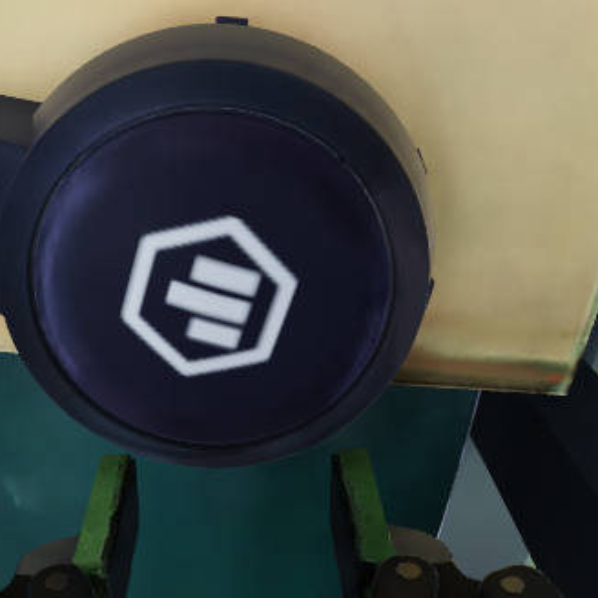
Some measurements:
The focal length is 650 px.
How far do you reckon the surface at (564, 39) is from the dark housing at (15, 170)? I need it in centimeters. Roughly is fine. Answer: 12 cm
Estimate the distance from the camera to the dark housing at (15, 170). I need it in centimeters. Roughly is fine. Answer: 11 cm
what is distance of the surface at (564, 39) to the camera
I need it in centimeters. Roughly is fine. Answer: 13 cm
